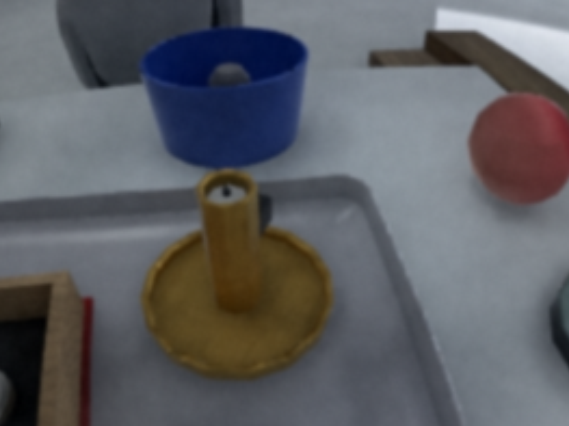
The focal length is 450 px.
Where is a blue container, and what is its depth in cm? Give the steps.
Pixel: (193, 137)
Opposite edges: (147, 97), (302, 97)
Size in the image = 302 - 147 = 155 px
Physical size ≈ 10.8 cm
Depth = focal length × physical size / size in the image = 450 × 10.8 / 155 = 31.4 cm
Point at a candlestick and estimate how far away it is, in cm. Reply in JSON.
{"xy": [241, 273], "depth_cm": 19.1}
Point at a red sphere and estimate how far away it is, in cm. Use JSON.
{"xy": [539, 156], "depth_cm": 22.1}
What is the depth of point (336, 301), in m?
0.21
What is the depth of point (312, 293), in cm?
21.4
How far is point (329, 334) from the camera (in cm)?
19.7
